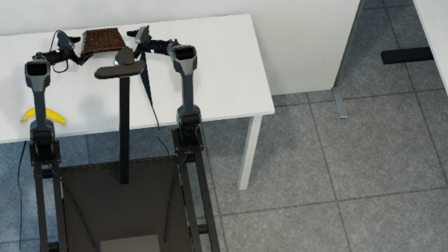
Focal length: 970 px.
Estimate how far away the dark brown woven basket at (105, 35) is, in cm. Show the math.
True span ≈ 10.0 cm
Edge pixels: (101, 28), (103, 51)
Span in pixels = √((103 - 101)² + (51 - 28)²) = 23 px
Depth = focal length · true span / span in pixels = 970 · 10.0 / 23 = 421.7 cm
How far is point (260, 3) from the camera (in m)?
4.551
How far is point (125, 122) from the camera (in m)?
3.639
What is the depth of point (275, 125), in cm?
511.8
